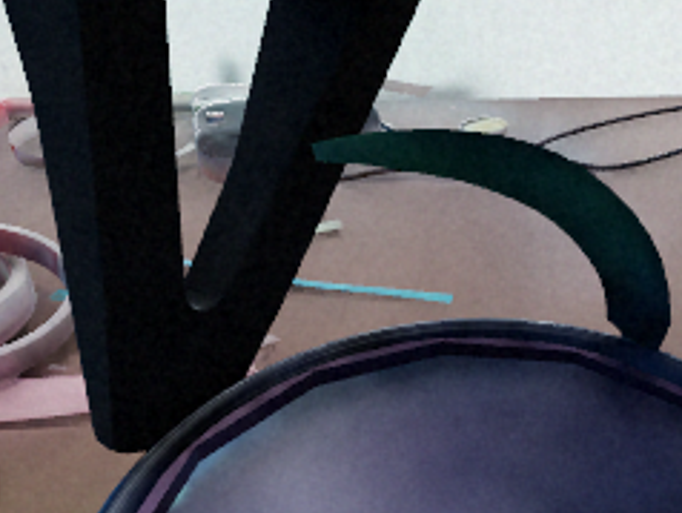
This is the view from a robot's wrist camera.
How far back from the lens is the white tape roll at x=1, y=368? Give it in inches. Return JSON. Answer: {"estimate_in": 13.1}
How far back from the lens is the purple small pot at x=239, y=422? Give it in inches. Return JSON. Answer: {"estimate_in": 3.8}
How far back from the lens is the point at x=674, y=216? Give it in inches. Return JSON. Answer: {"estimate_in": 15.7}
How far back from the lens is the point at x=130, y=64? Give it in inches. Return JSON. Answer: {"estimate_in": 3.2}
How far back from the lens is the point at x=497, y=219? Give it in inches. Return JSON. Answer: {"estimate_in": 16.4}
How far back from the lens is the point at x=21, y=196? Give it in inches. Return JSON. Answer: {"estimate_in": 19.3}
